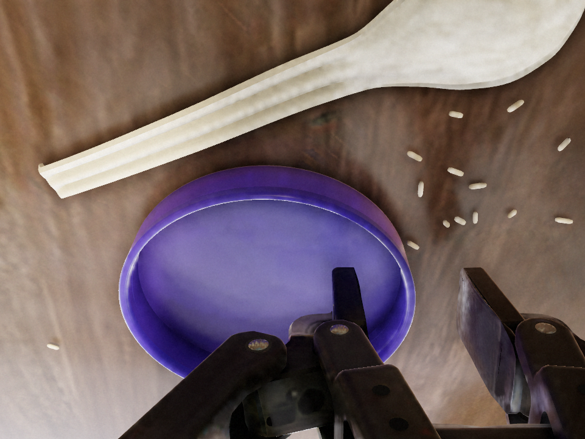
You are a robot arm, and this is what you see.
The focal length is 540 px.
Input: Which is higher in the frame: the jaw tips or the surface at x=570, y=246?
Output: The surface at x=570, y=246.
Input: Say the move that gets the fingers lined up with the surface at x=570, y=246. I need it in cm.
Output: 5.6 centimeters right, 1.2 centimeters up.
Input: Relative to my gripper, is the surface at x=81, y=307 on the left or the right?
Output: Left.
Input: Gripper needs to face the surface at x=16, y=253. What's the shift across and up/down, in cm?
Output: 12.6 centimeters left, 1.1 centimeters up.
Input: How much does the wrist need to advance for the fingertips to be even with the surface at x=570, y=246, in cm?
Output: About 1.3 centimeters.
